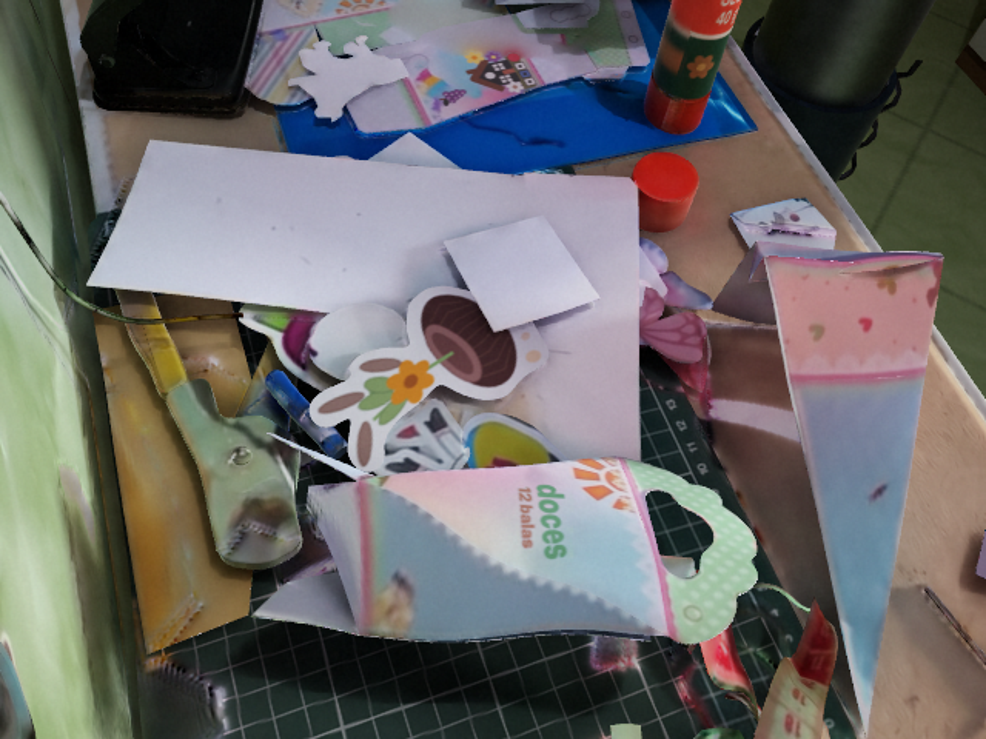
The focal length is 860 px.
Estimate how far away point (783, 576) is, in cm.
32.5
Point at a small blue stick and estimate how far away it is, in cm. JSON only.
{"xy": [325, 436], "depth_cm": 30.7}
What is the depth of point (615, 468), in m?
0.30
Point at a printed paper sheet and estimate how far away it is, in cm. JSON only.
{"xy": [486, 56], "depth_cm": 45.2}
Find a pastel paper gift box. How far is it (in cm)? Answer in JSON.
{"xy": [435, 535], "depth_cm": 24.9}
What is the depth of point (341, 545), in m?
0.25
